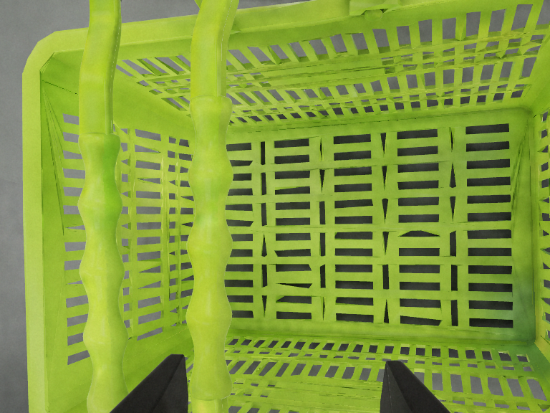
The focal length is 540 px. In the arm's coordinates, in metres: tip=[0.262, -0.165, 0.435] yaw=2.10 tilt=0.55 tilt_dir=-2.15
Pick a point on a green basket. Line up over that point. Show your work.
Green basket: at (84, 64)
Going straight down, the gripper lands at: (397, 259)
Offset right in the image: about -0.067 m
Offset up in the image: about 0.075 m
Image right, in the arm's axes = (cos(yaw), sin(yaw)) = (cos(2.10), sin(2.10)) = (-0.505, 0.863)
Image up, in the arm's axes = (-sin(yaw), cos(yaw)) = (-0.863, -0.505)
Move = offset right * image right + offset up * image up = -0.067 * (-0.505, 0.863) + 0.075 * (-0.863, -0.505) = (-0.031, -0.096) m
New position = tip + move = (0.262, -0.165) + (-0.031, -0.096) = (0.231, -0.261) m
Length of the move = sqrt((-0.031)^2 + (-0.096)^2) = 0.101 m
Lined up before moving (within 0.02 m)? 0.101 >= 0.02, so no
